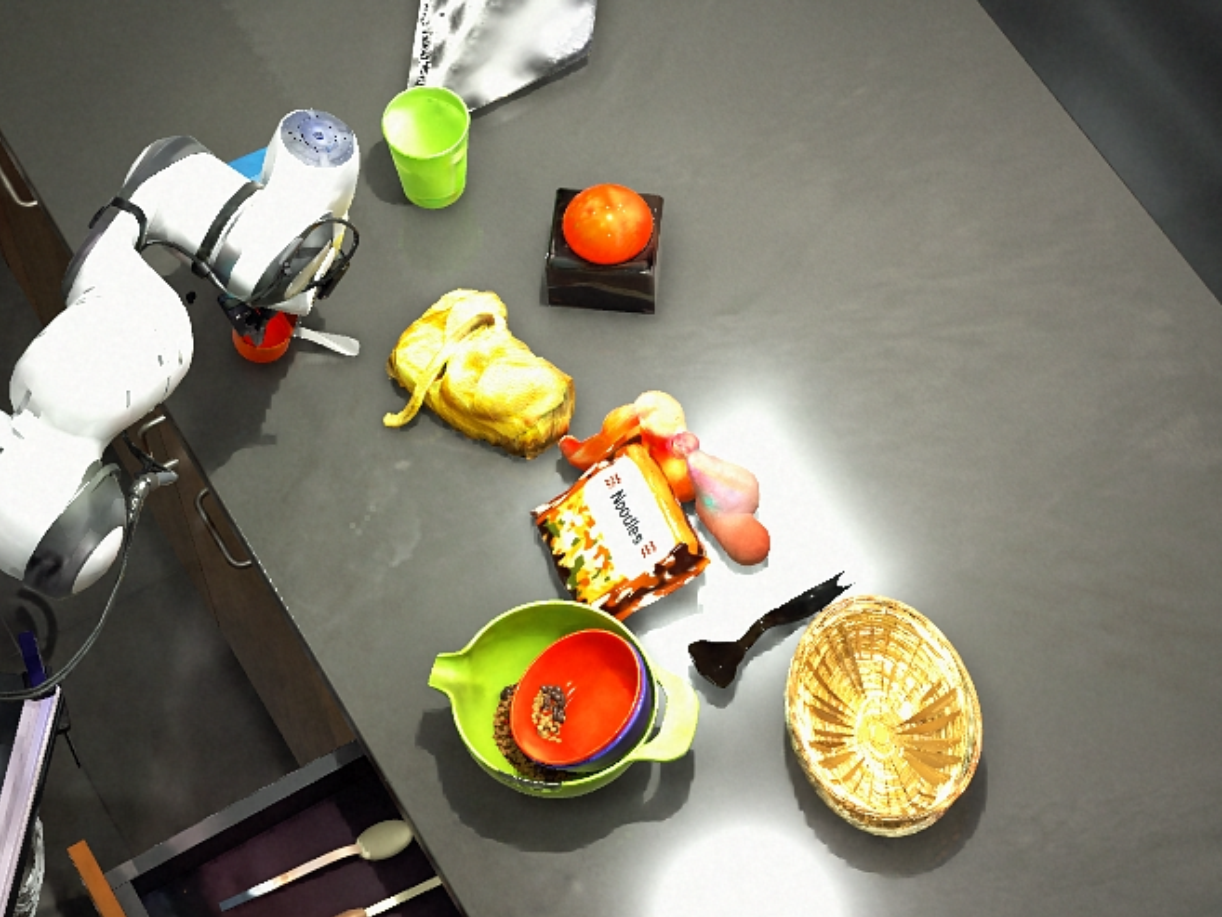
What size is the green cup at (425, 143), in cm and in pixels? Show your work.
Physical size ~ 12.8 cm
Edge pixels: (425, 85), (425, 207)
Apparent size = 207 - 85 = 122 px
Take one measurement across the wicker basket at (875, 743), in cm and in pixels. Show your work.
Physical size ~ 17.5 cm
Edge pixels: (799, 750), (965, 668)
Apparent size = sqrt((965 - 799)**2 + (750 - 668)**2) = 185 px
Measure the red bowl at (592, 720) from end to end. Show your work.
Physical size ~ 14.0 cm
Edge pixels: (522, 751), (630, 643)
Apparent size = sqrt((630 - 522)**2 + (751 - 643)**2) = 153 px
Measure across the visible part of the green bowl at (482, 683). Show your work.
Physical size ~ 19.2 cm
Edge pixels: (472, 757), (646, 652)
Apparent size = sqrt((646 - 472)**2 + (757 - 652)**2) = 203 px
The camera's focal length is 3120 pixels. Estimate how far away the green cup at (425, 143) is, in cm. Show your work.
Depth = focal length * physical size / apparent size = 3120 * 12.8 / 122 = 327.3 cm
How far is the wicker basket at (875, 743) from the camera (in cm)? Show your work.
Depth = focal length * physical size / apparent size = 3120 * 17.5 / 185 = 295.1 cm
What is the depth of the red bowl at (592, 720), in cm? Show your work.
Depth = focal length * physical size / apparent size = 3120 * 14.0 / 153 = 285.5 cm
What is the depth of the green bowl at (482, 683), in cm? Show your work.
Depth = focal length * physical size / apparent size = 3120 * 19.2 / 203 = 295.1 cm
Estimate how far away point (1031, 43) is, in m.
4.380
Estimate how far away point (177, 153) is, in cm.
278.7
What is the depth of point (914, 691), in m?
2.924
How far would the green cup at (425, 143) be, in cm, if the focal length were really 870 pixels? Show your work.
Depth = focal length * physical size / apparent size = 870 * 12.8 / 122 = 91.3 cm
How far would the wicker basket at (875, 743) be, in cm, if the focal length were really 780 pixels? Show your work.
Depth = focal length * physical size / apparent size = 780 * 17.5 / 185 = 73.8 cm
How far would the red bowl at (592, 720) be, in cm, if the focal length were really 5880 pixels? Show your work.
Depth = focal length * physical size / apparent size = 5880 * 14.0 / 153 = 538.0 cm
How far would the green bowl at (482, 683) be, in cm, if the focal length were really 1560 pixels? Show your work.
Depth = focal length * physical size / apparent size = 1560 * 19.2 / 203 = 147.5 cm
